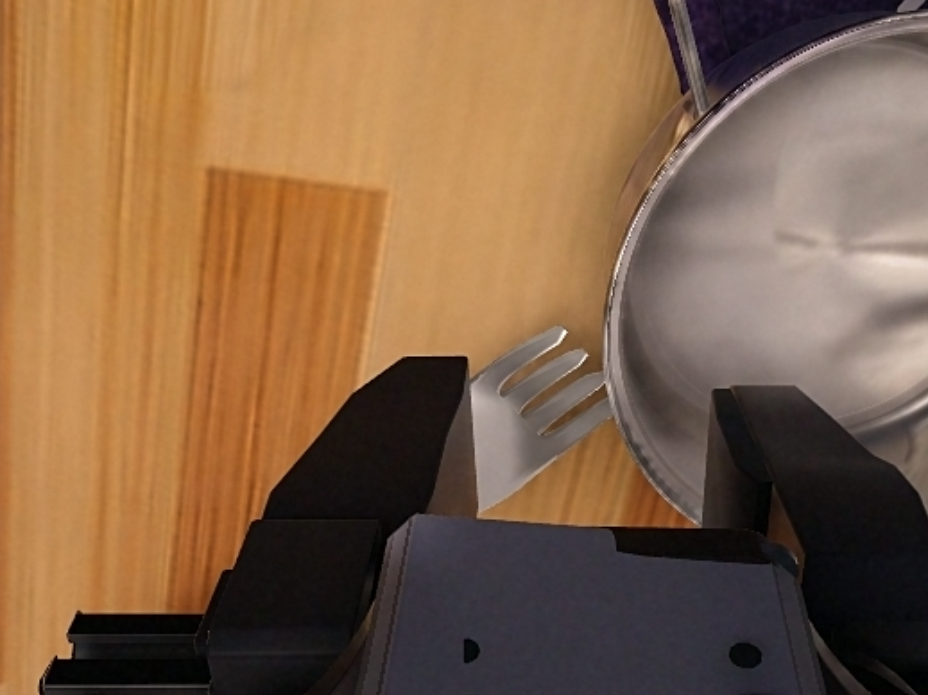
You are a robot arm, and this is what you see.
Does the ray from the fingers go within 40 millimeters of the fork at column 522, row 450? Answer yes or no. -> no
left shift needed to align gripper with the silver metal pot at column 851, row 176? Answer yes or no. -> no
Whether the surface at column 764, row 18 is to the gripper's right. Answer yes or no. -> yes
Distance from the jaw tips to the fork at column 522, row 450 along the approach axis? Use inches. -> Estimated 2.8 inches.
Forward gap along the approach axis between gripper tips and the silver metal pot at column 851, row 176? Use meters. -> Around 0.080 meters forward.
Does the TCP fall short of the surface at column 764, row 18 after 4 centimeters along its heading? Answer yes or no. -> yes
